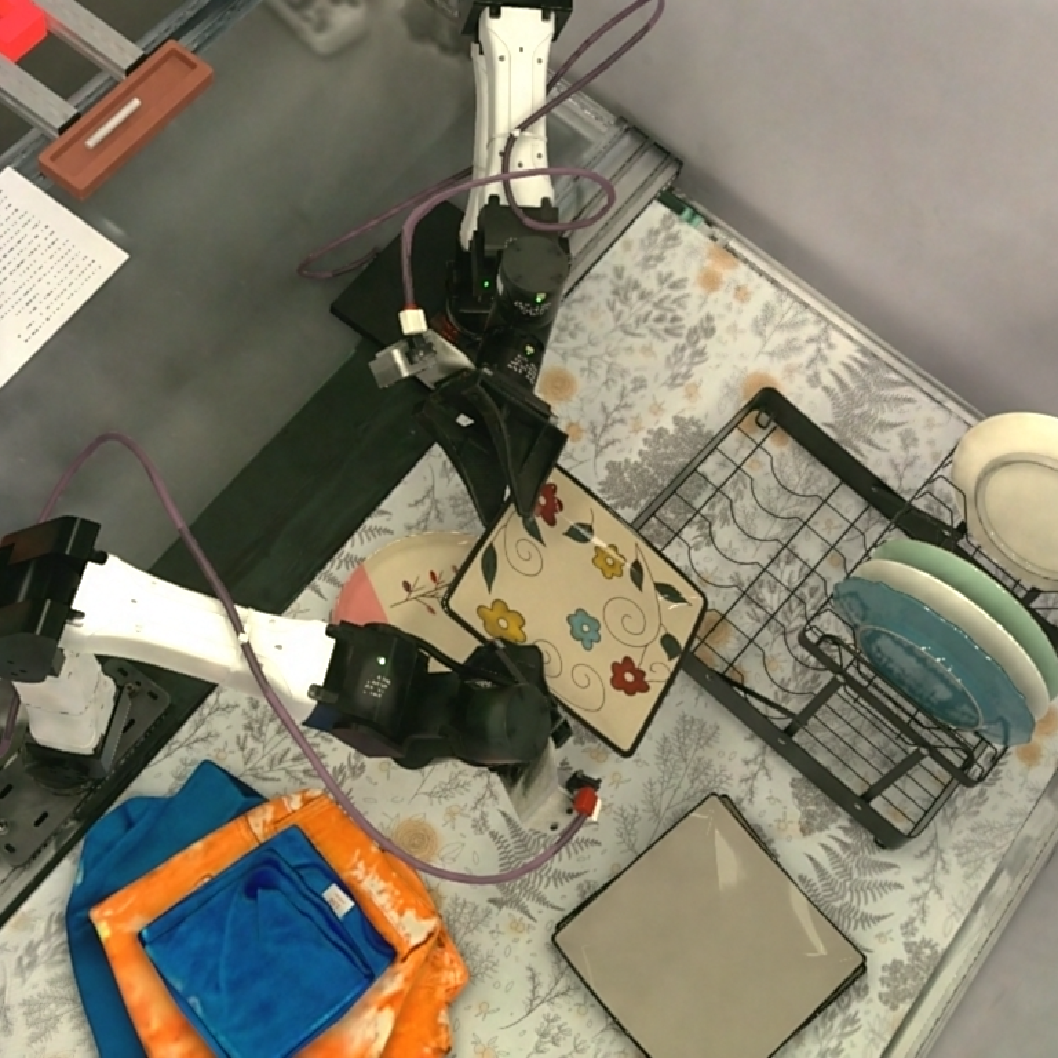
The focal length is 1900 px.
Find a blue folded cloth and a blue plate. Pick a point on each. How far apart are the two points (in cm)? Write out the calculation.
Blue folded cloth: at (277, 909), depth ≈ 161.8 cm
Blue plate: at (949, 657), depth ≈ 154.9 cm
Gap across the image ≈ 60.4 cm
Depth gap = 161.8 − 154.9 = 6.9 cm
Straight-line distance = √(gap across the image² + depth gap²) = √(60.4² + 6.9²) = 60.8 cm
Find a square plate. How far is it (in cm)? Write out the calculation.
Pixel: (755, 948)
Edge pixels: (626, 865), (787, 1042)
Size in pixels = √((787 − 626)² + (1042 − 865)²) = 239 px
True size ≈ 21.7 cm
Depth = focal length × true size / size in pixels = 1900 × 21.7 / 239 = 172.5 cm
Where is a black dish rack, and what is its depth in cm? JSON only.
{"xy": [816, 444], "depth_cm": 196.5}
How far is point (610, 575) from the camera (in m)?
1.701
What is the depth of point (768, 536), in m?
1.965
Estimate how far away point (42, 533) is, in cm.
132.6
